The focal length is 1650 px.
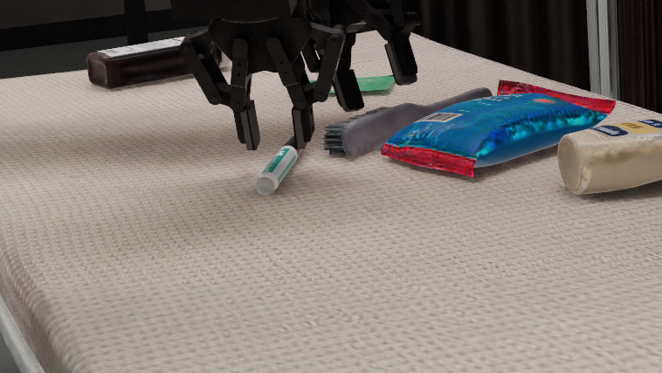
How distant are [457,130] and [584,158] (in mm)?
146

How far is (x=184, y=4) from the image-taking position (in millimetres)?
1221

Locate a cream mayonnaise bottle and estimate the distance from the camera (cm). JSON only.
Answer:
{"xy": [617, 145], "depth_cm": 120.2}

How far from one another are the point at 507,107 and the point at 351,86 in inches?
6.71

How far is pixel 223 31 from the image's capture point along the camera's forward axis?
1.301m

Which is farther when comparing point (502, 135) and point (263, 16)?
point (502, 135)

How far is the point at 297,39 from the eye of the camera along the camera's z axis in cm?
129.4

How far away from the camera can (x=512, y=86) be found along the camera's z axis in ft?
4.795

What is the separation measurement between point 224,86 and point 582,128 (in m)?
0.301

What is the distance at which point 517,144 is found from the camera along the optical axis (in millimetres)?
1327

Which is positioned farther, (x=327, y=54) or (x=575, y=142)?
(x=327, y=54)

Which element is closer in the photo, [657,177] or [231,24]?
[657,177]

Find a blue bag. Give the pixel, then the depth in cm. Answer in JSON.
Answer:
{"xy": [467, 132], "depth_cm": 131.3}

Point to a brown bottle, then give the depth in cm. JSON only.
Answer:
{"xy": [171, 61], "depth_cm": 181.2}

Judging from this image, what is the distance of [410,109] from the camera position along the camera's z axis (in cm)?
145.2

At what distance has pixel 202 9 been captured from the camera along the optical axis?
4.003 ft

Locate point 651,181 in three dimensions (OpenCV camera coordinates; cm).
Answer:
(23.5, -0.4, 121.3)

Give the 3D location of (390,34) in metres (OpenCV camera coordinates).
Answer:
(0.051, -0.131, 1.416)

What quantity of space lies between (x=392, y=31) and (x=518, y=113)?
5.64 inches

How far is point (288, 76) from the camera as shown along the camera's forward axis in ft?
4.280
